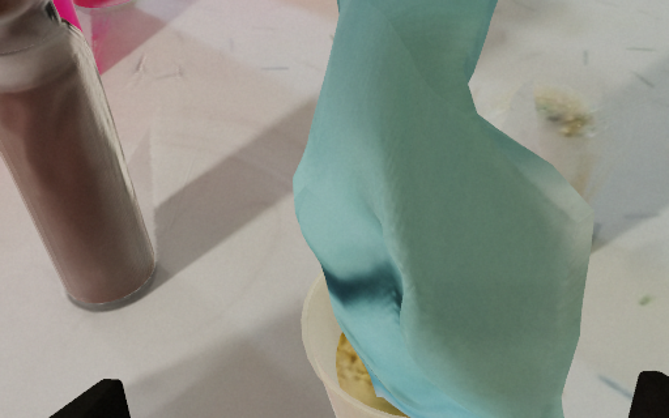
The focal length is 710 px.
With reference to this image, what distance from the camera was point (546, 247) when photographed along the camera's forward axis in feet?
0.366

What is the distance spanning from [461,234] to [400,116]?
0.025 meters

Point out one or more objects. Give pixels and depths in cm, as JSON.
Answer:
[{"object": "blue crumpled cloth", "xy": [421, 290], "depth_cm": 13.8}]

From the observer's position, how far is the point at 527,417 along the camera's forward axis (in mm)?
139

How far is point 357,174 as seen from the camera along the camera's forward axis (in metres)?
0.156

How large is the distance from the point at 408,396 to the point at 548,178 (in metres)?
0.093

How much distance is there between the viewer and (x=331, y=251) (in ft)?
0.553

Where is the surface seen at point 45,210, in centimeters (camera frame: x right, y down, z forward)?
(-16.2, 0.1, 39.9)

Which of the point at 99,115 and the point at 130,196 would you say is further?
the point at 130,196

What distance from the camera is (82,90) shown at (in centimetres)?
35.9

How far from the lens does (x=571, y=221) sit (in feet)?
0.341

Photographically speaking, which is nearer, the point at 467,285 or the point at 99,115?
the point at 467,285

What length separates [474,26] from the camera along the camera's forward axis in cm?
13.0

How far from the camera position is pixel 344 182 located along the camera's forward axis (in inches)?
6.37

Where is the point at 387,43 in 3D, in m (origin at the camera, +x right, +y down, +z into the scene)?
(0.010, -0.031, 0.134)

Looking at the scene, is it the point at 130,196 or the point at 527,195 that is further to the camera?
the point at 130,196

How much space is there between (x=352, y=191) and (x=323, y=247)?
0.66 inches
